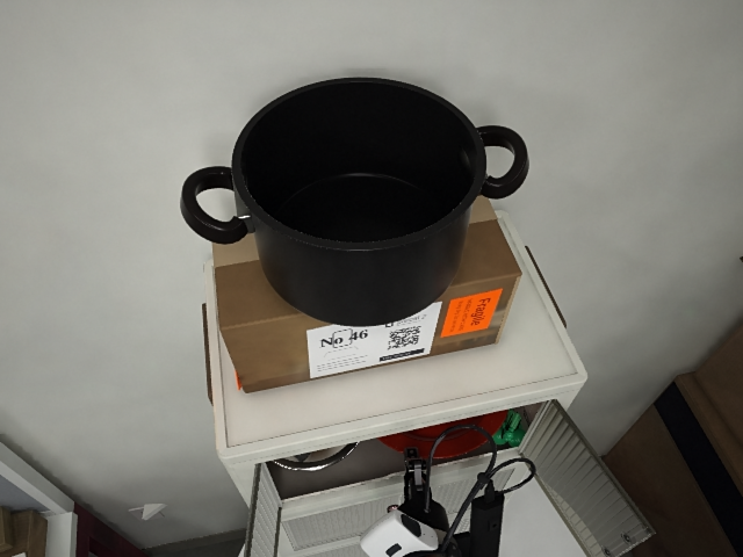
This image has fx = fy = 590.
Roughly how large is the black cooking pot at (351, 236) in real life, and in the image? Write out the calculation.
Real span ≈ 25.5 cm
Opposite edges: (256, 113), (461, 260)
Apparent span = √((461 - 256)² + (260 - 113)²) = 252 px
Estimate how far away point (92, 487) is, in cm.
150.9
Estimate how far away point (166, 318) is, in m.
1.007
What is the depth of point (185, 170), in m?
0.764
